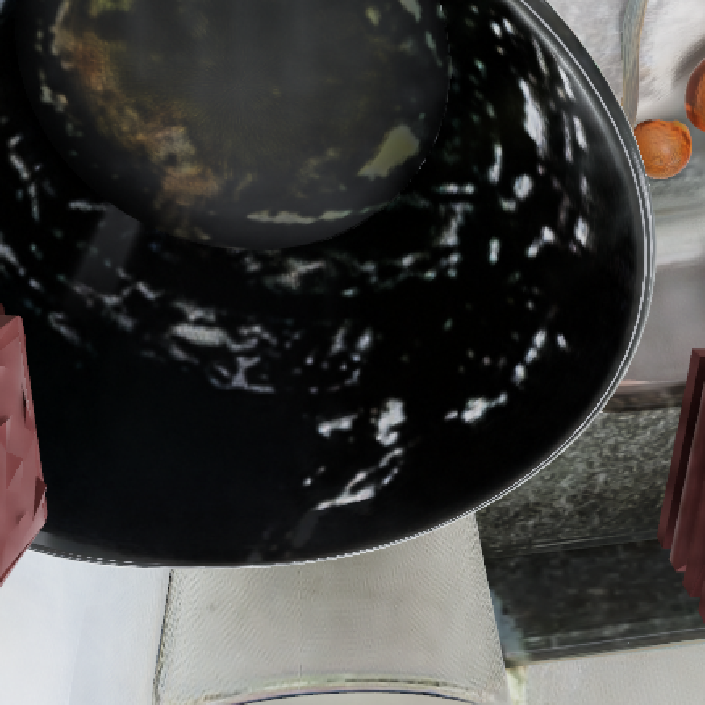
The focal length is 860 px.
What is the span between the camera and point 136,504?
0.31 m

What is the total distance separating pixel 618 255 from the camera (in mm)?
222

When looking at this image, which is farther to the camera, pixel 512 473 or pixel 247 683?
pixel 247 683

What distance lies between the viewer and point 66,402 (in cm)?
31.6

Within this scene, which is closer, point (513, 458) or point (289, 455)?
point (513, 458)

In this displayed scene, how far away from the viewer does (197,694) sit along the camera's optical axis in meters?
0.36

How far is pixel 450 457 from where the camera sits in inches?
11.60

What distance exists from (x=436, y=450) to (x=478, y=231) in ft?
0.27

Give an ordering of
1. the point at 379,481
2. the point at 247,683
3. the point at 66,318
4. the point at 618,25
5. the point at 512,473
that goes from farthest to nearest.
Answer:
the point at 618,25 > the point at 247,683 > the point at 66,318 > the point at 379,481 > the point at 512,473

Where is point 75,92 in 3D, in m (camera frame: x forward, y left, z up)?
(0.321, 0.099, 0.092)

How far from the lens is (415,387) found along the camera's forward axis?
12.67 inches

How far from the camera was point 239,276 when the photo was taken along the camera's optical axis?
0.37 m

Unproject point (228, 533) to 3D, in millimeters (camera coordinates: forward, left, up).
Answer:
(307, 44, -65)

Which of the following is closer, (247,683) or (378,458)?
(378,458)

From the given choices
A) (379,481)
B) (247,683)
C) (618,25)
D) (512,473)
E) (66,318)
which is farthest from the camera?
(618,25)

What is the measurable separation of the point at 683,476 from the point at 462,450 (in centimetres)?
21.5

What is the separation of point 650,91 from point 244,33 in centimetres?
31.3

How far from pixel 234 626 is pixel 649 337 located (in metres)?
0.32

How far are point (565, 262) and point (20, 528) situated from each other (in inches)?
8.43

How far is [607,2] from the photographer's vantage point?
1.591 ft

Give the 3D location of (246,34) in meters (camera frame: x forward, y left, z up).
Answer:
(0.307, 0.036, 0.109)

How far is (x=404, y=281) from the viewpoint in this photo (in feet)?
1.14

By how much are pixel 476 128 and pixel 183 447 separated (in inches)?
6.30
